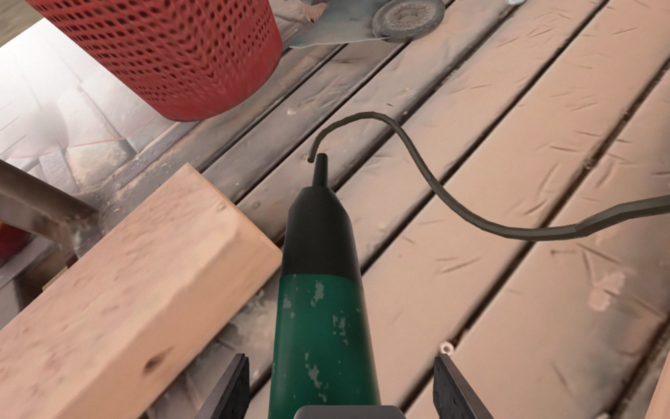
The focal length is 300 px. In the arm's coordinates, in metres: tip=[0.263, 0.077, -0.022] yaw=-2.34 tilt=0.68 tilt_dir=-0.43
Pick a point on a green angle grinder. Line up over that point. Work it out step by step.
Green angle grinder: pixel (324, 289)
Spot straight below the gripper: (360, 379)
Error right in the image ≈ -0.010 m
Error up in the image ≈ 0.043 m
Image right, in the arm's axes = (cos(yaw), sin(yaw)) = (cos(-2.34), sin(-2.34)) = (-0.696, -0.718)
Image up, in the arm's axes = (-sin(yaw), cos(yaw)) = (0.718, -0.696)
Move = error right * image right + error up * image up = -0.010 * (-0.696, -0.718) + 0.043 * (0.718, -0.696) = (0.038, -0.023) m
Goal = tip + move = (0.263, 0.077) + (0.038, -0.023) = (0.301, 0.054) m
Length of the move = sqrt(0.038^2 + (-0.023)^2) = 0.044 m
Lined up before the move (within 0.02 m)? 0.044 >= 0.02, so no
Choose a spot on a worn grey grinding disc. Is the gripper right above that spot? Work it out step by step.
Worn grey grinding disc: pixel (390, 17)
Spot straight below the gripper: (360, 379)
Error right in the image ≈ 0.052 m
Error up in the image ≈ 0.378 m
Image right, in the arm's axes = (cos(yaw), sin(yaw)) = (cos(-2.34), sin(-2.34)) = (-0.696, -0.718)
Image up, in the arm's axes = (-sin(yaw), cos(yaw)) = (0.718, -0.696)
Move = error right * image right + error up * image up = 0.052 * (-0.696, -0.718) + 0.378 * (0.718, -0.696) = (0.235, -0.300) m
Goal = tip + move = (0.263, 0.077) + (0.235, -0.300) = (0.498, -0.223) m
Length of the move = sqrt(0.235^2 + (-0.300)^2) = 0.381 m
Lined up (within 0.02 m)? 0.381 >= 0.02, so no
